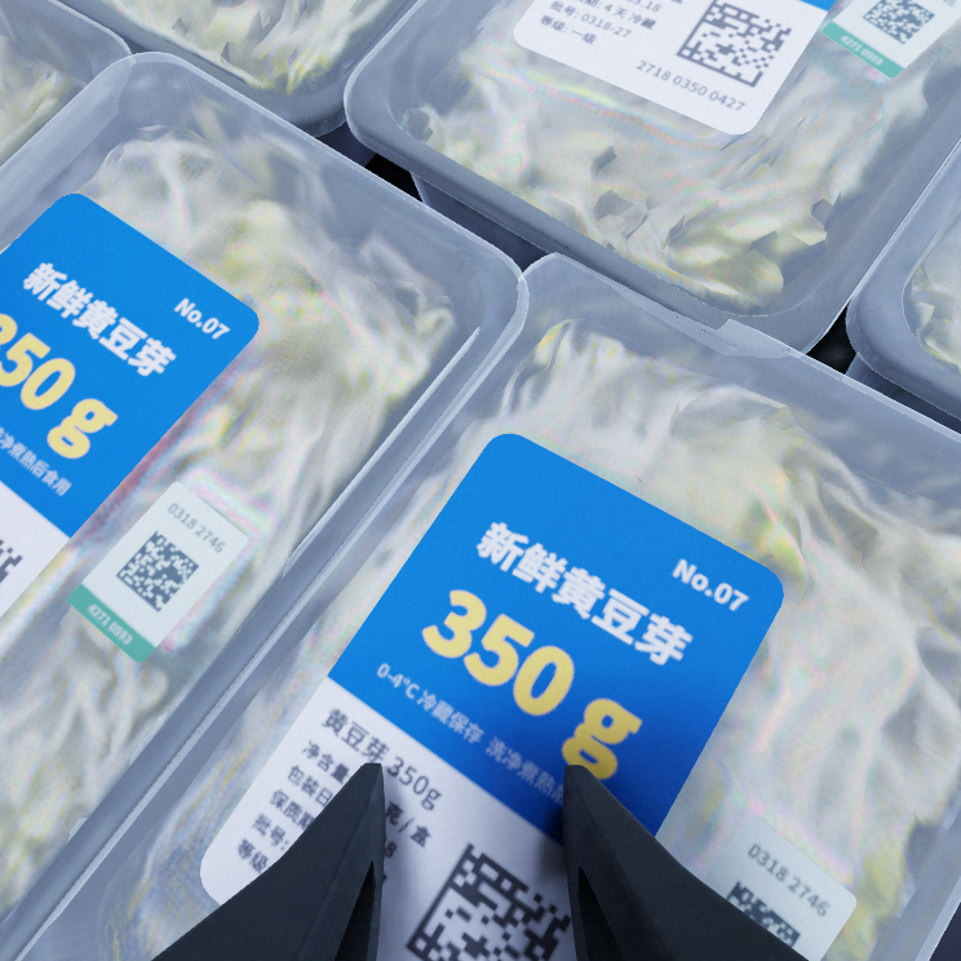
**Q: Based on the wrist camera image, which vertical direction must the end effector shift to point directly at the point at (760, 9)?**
Up.

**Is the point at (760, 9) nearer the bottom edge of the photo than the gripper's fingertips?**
No.

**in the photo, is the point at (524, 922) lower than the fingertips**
Yes.

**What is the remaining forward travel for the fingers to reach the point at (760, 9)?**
10.6 cm.

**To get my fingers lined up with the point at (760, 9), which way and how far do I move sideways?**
6.3 cm to the right.

